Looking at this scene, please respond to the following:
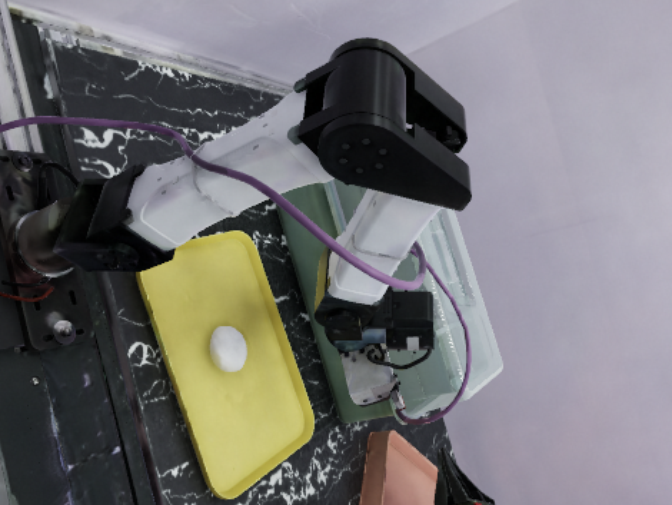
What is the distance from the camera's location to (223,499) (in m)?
0.78

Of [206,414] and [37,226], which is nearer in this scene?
[37,226]

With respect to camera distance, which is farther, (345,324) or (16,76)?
(16,76)

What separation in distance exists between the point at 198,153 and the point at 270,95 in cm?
61.2

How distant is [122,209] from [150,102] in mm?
348

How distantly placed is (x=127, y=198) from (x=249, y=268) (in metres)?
0.37

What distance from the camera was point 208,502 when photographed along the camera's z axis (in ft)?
2.48

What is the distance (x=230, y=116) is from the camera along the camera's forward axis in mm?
1009

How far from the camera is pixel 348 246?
0.60 meters

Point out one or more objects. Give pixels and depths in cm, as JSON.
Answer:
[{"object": "white dough ball", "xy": [220, 345], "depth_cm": 81.2}, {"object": "yellow tray", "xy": [209, 282], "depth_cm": 85.8}]

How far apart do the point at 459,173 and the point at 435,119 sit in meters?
0.07

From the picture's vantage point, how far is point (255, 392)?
86.8 centimetres

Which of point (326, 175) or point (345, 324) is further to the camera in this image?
point (345, 324)

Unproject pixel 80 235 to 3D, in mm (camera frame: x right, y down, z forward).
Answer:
(-233, -16, 608)

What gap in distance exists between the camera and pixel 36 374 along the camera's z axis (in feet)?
2.08

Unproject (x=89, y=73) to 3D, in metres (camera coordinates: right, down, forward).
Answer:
(-0.296, -0.215, 0.797)

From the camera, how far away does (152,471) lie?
0.71 m

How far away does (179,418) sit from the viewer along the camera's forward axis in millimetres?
757
